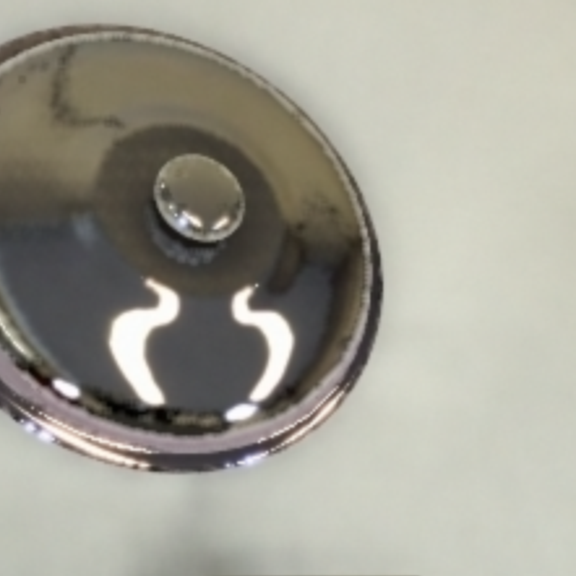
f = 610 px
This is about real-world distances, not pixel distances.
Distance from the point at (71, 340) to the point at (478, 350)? 96 mm
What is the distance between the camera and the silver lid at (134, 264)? 112 mm
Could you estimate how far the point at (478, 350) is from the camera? 152 mm
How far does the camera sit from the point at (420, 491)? 130 mm
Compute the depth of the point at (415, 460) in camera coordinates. 133 mm
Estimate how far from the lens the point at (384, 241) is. 153 mm
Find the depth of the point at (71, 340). 105 mm
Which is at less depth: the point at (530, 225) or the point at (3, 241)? the point at (3, 241)
